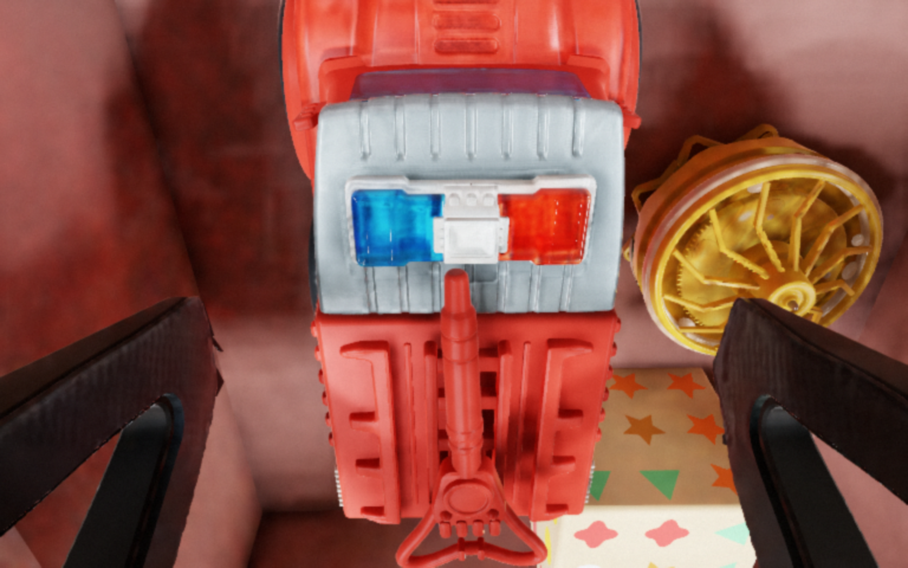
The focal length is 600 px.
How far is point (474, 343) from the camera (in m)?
0.08
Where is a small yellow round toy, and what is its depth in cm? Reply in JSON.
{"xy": [747, 227], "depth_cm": 12.6}
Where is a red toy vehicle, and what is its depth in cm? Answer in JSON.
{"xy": [417, 160], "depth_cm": 7.2}
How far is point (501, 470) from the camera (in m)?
0.10
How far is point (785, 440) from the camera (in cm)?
7.5
